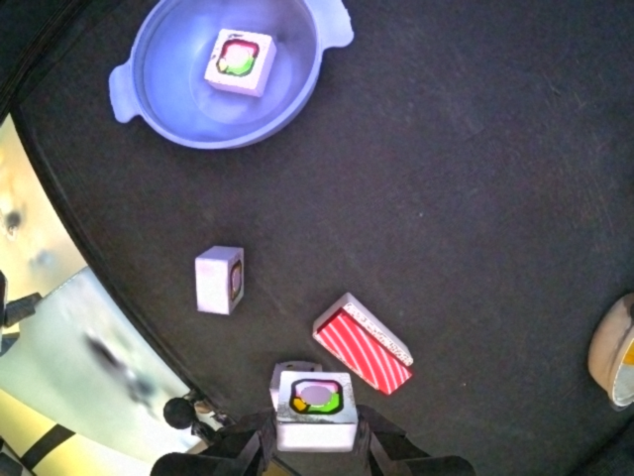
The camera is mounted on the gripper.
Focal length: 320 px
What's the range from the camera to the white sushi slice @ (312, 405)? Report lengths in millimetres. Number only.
138
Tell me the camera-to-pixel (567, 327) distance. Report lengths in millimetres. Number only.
237
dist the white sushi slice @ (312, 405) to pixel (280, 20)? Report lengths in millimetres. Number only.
237
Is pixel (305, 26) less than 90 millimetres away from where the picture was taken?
no
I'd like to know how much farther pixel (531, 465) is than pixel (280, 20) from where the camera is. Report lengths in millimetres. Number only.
88
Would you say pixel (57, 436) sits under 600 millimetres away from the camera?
no
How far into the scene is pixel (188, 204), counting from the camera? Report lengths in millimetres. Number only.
225
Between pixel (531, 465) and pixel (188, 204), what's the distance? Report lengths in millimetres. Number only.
494
